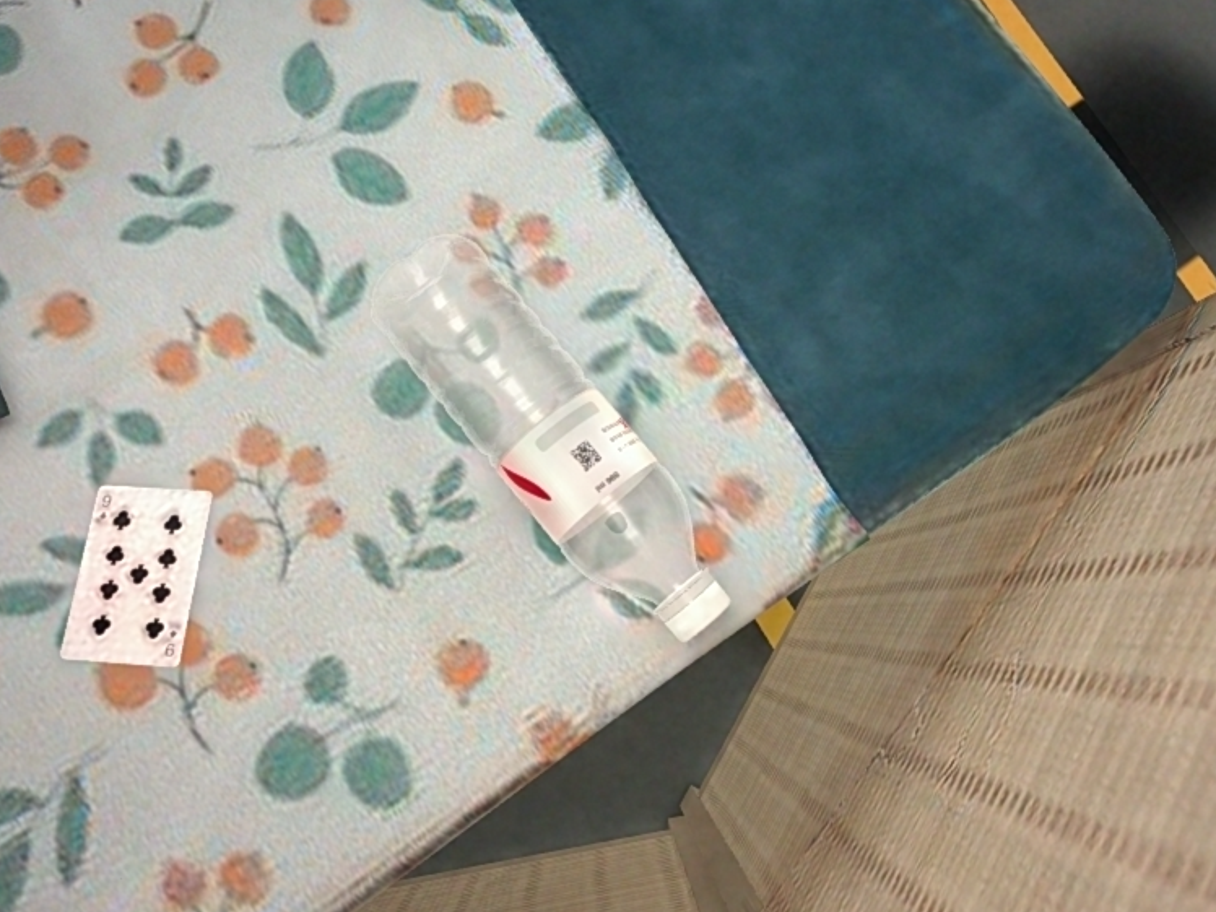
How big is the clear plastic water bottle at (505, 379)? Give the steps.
Physical span ≈ 20.6 cm
Edge pixels: (406, 258), (689, 602)
Apparent span = √((689 − 406)² + (602 − 258)²) = 445 px
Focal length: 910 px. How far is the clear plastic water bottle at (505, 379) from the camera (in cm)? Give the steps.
Depth = focal length × physical span / apparent span = 910 × 20.6 / 445 = 42.1 cm
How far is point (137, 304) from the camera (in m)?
0.473
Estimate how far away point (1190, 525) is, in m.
0.429
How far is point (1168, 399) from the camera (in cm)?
52.1
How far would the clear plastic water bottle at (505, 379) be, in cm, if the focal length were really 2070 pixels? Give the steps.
Depth = focal length × physical span / apparent span = 2070 × 20.6 / 445 = 95.8 cm
